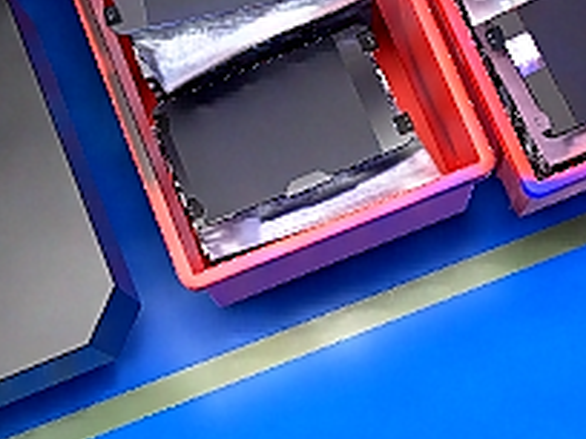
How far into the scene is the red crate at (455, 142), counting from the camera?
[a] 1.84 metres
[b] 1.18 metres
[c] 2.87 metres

[a]

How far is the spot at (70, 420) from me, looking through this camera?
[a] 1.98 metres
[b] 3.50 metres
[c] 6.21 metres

[a]

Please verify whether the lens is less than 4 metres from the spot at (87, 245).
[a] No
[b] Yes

[b]

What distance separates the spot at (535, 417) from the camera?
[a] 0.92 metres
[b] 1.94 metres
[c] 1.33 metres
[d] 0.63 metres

[b]

